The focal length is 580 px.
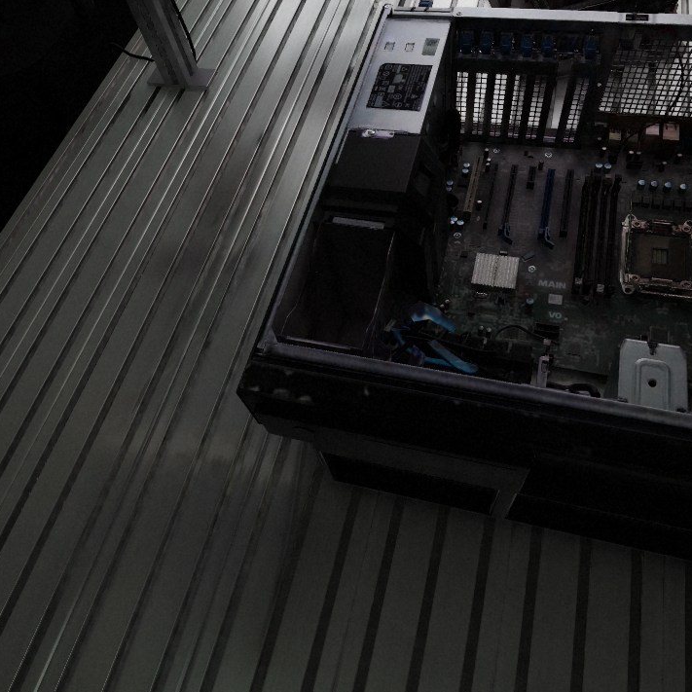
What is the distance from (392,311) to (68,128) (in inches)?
74.64

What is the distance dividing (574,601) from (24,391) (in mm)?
580

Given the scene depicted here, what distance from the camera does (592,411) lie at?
0.362m

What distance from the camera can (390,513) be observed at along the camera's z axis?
521 millimetres

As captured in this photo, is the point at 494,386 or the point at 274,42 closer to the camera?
the point at 494,386

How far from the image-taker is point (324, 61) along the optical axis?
850mm

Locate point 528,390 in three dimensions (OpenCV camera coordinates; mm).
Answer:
(118, 29, 374)

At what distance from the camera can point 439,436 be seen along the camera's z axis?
0.377m

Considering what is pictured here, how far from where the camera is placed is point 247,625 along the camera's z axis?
0.493 m

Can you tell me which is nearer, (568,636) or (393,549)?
(568,636)

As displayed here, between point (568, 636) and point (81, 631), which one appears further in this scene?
point (81, 631)

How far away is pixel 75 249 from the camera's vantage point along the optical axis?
73.1cm

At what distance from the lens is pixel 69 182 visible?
0.791 meters

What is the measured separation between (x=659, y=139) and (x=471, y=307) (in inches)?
11.58

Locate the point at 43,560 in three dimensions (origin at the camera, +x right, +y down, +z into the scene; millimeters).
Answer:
(-279, 198, 545)

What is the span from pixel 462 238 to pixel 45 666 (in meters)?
0.557

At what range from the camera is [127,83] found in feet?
2.894

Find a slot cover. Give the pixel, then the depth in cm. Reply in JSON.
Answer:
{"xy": [460, 65], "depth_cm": 61.4}

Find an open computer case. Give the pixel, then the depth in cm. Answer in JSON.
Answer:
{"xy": [608, 381], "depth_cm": 47.5}
